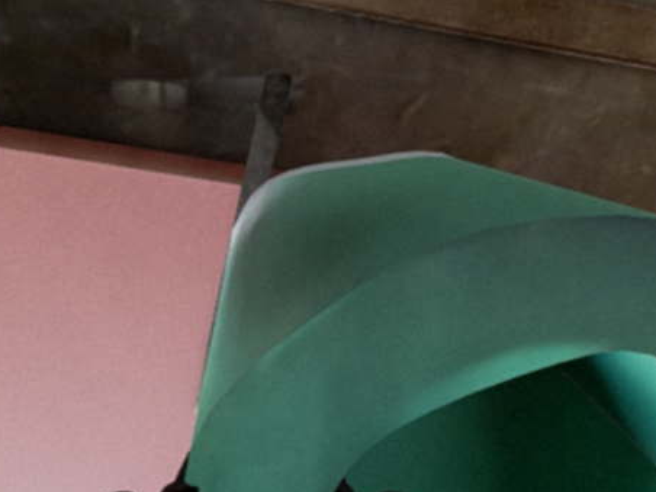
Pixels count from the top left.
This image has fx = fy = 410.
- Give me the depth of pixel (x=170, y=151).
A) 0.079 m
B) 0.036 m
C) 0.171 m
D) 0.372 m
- D
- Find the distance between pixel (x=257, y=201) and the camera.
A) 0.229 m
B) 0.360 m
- A
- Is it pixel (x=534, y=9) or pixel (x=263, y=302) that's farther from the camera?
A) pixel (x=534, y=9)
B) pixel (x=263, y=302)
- A
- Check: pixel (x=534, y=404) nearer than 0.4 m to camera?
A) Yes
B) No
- A
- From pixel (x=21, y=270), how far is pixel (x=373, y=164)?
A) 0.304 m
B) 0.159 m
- A
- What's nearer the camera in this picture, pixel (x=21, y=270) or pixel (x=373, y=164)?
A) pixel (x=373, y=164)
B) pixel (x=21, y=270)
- A
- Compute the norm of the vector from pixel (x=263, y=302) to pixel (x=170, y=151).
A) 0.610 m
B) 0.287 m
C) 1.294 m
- B
